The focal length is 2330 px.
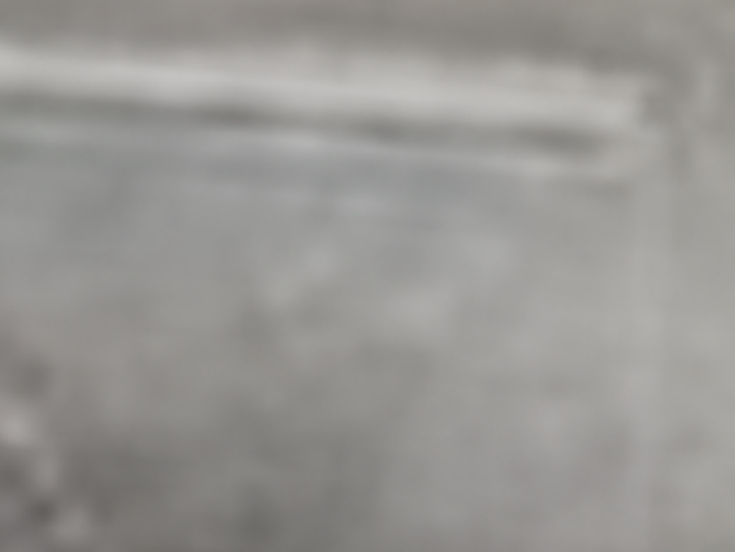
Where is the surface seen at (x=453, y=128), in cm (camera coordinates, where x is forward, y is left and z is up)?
(20.1, -0.7, 1.3)

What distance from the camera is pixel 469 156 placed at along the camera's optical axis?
0.201 meters

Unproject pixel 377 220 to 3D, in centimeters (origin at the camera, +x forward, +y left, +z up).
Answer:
(20.0, -0.1, 0.5)

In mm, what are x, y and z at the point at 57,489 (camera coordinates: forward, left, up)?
(196, 26, -18)

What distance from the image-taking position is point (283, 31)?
0.202m

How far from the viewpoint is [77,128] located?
0.201m

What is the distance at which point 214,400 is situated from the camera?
19.7 centimetres

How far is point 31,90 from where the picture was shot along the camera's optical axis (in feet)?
0.660

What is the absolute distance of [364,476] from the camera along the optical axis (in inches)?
7.74

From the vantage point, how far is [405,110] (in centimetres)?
20.1

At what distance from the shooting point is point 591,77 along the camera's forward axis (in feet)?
0.661

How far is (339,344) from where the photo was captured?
7.80 inches
